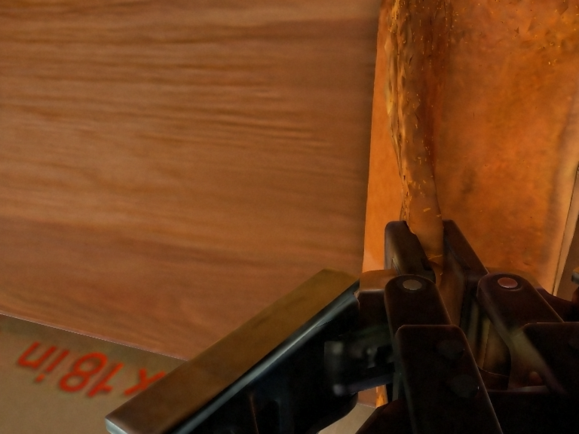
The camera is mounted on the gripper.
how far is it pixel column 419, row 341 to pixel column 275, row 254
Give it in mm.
About 194 mm.
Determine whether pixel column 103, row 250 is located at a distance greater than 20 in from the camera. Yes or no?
No.
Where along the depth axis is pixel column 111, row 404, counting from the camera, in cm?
About 35.0 cm.
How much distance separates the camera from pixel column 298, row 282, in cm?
About 28.6 cm.
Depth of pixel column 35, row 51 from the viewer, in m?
About 0.295 m.
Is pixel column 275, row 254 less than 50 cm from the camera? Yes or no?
Yes.
